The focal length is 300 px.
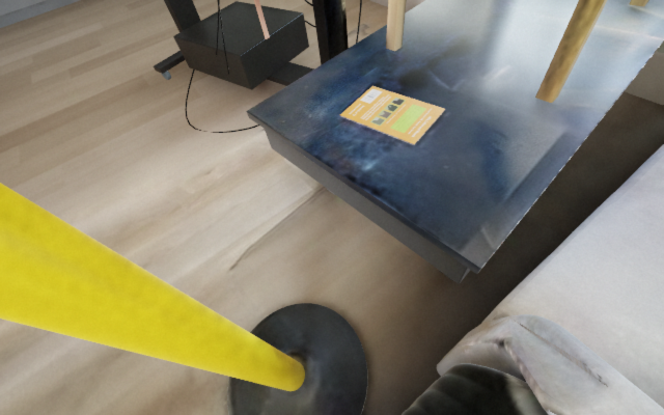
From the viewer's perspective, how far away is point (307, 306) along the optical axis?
0.829m

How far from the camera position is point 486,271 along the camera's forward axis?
33.72 inches

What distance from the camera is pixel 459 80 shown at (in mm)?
736

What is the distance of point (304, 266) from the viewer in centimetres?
93.9

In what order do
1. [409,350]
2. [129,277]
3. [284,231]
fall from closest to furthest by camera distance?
[129,277] → [409,350] → [284,231]

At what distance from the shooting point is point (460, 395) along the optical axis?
0.346 metres

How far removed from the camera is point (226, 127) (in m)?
1.421

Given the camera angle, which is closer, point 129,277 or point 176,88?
point 129,277

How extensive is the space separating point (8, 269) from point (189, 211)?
3.439 ft

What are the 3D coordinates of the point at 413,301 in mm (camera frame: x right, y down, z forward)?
(224, 258, 833)

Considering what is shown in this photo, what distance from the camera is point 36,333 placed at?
921mm

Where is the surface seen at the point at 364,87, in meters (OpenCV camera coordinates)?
(0.083, -0.304, 0.768)

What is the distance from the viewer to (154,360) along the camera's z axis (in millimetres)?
828

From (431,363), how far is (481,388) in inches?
17.60

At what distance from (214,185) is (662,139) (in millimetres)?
1627

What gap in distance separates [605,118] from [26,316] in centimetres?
159.9

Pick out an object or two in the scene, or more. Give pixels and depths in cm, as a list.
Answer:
- barrier post (149, 317): 24.6 cm
- picture book (393, 106): 70.1 cm

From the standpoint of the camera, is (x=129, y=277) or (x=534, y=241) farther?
(x=534, y=241)
